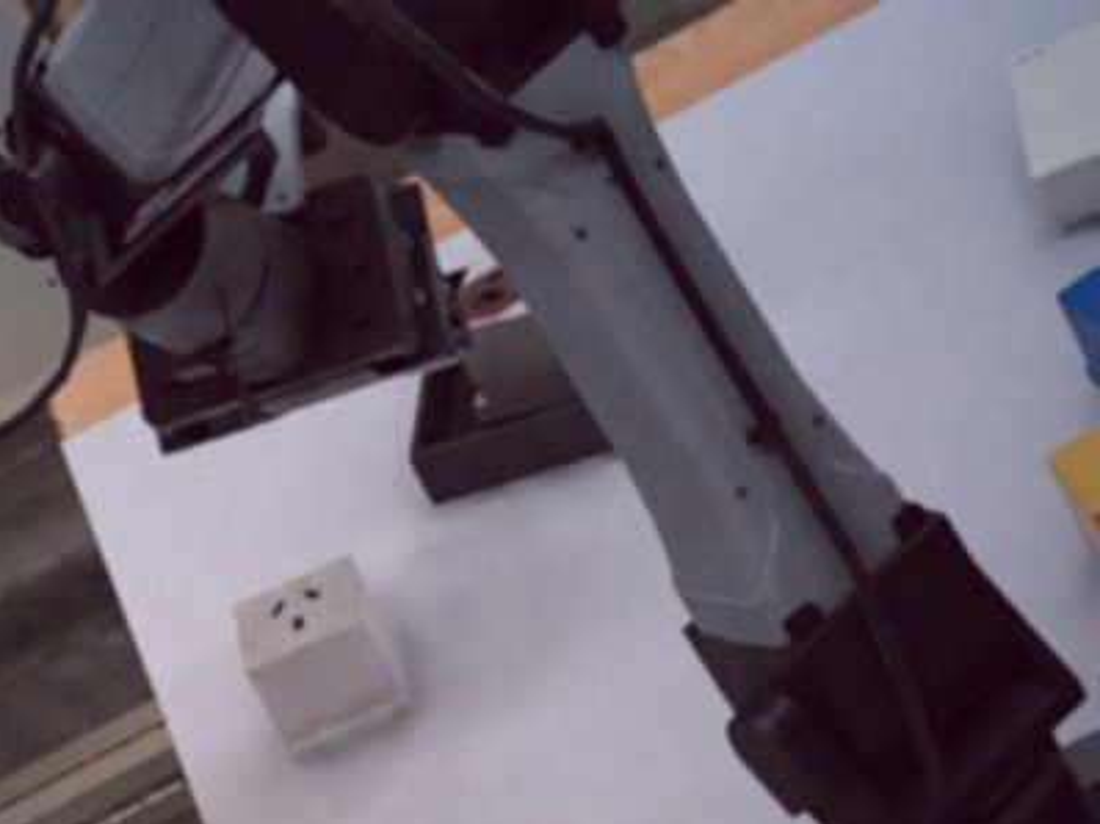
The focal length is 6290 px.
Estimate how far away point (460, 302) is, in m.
2.351
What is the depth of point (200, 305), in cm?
210.3
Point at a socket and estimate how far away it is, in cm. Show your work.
Pixel: (327, 692)
Edge pixels: (288, 581), (359, 739)
Span in pixels = √((359 − 288)² + (739 − 581)²) = 173 px
Actual span ≈ 6.4 cm
Distance from the camera = focal length × actual span ÷ span in pixels = 6290 × 6.4 ÷ 173 = 232.7 cm
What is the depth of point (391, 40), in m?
1.781
